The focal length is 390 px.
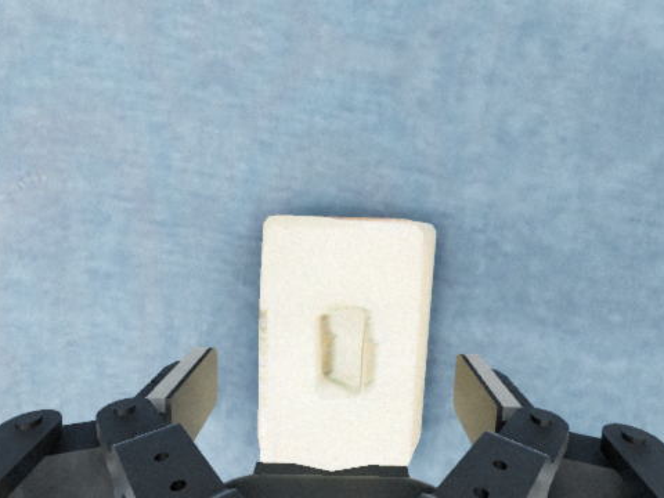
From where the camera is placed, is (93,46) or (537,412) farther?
(93,46)

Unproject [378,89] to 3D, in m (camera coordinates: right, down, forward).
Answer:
(0.021, -0.071, 0.173)

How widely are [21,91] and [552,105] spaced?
9.30 inches

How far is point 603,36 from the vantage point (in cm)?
16.6

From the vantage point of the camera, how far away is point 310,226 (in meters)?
0.155

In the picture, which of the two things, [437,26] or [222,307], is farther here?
[222,307]

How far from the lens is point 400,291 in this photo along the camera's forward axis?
15.7cm

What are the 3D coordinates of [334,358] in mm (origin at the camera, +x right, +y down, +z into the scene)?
(1, 50, 177)

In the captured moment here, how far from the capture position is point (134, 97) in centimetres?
17.7

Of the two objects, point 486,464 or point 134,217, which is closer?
point 486,464

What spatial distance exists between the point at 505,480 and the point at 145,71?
0.196 m

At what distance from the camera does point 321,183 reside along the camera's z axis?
0.590 feet

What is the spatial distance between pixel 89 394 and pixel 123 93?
0.147 meters

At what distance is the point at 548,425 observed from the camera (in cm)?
9.1

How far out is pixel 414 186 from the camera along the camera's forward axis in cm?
17.8

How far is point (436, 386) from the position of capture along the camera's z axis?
0.633 ft

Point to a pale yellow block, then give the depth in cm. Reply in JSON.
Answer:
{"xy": [357, 321], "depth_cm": 17.5}

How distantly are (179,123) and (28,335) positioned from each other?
5.03 inches
